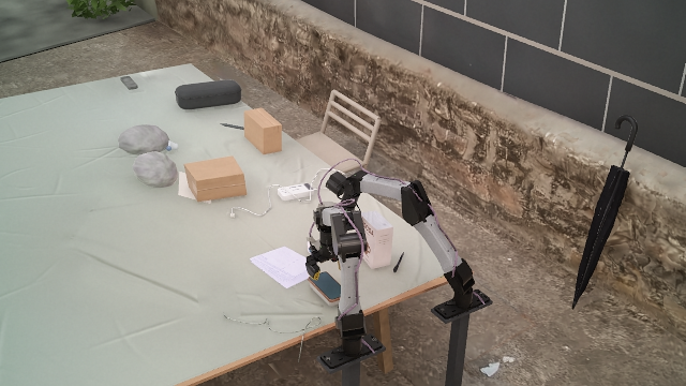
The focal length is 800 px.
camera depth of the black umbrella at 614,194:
10.5 ft.
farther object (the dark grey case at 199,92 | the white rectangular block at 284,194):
The dark grey case.
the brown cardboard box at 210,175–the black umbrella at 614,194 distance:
5.4 ft.
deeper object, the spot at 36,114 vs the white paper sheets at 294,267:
The spot at 36,114.
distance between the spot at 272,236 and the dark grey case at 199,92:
4.4 ft.
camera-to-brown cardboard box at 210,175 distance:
10.9 ft.
